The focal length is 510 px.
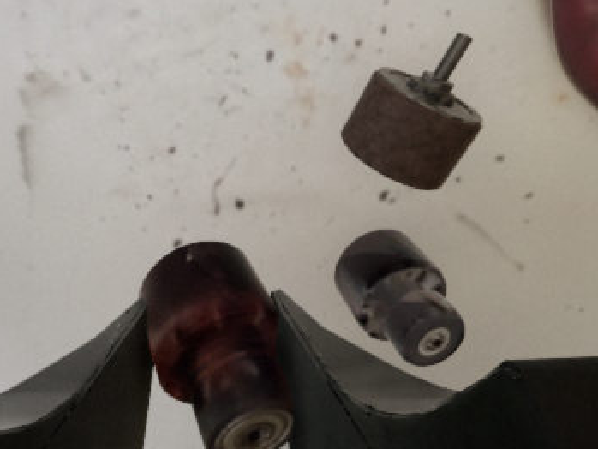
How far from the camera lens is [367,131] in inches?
6.19

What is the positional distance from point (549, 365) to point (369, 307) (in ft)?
0.540

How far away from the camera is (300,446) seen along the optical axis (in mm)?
111

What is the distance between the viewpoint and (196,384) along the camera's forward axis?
0.395 feet

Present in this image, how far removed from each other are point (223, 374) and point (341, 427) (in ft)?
0.149

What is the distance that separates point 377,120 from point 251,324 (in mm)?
72

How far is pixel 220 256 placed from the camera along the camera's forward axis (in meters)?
0.134

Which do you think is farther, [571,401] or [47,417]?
[47,417]

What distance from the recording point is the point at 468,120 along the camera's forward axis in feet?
0.498

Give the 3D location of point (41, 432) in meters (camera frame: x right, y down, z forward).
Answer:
(-0.032, 0.026, 0.061)

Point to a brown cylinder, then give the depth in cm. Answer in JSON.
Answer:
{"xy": [393, 105], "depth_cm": 15.0}

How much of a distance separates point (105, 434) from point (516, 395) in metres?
0.078

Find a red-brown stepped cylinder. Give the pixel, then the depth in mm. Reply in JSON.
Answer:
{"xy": [233, 321], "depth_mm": 121}

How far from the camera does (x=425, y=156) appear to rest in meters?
0.154

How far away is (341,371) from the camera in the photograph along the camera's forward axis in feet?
0.278

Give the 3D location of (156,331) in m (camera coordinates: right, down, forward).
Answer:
(-0.036, 0.026, 0.124)

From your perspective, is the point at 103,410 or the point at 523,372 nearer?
the point at 523,372

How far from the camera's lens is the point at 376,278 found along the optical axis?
0.193 meters
